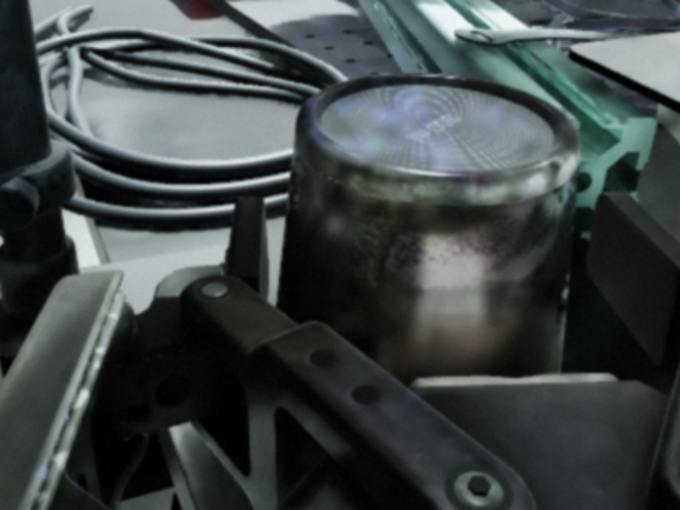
The direct distance between the cable coil at (225, 184) and point (12, 414) works out to 15.9 cm.
The scene depth at point (594, 21) is 31.7 cm.
Point (449, 109) has a depth from the camera of 14.9 cm.
